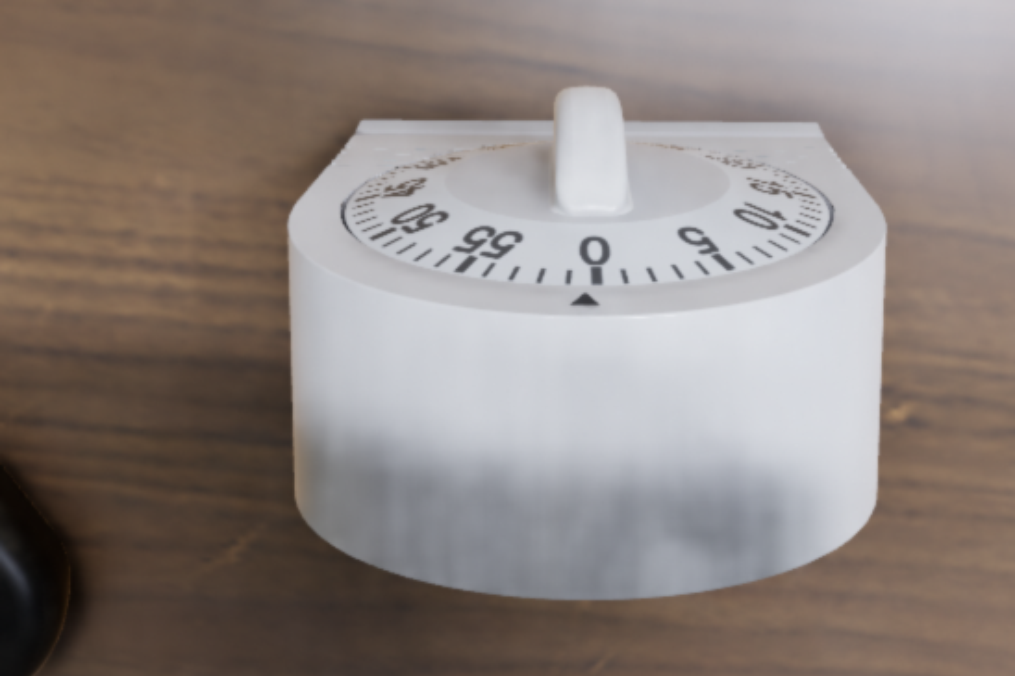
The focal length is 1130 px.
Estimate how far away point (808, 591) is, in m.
0.215
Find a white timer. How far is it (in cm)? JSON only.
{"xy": [602, 391], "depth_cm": 11.5}
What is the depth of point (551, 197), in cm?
13.8
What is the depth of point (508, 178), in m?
0.145
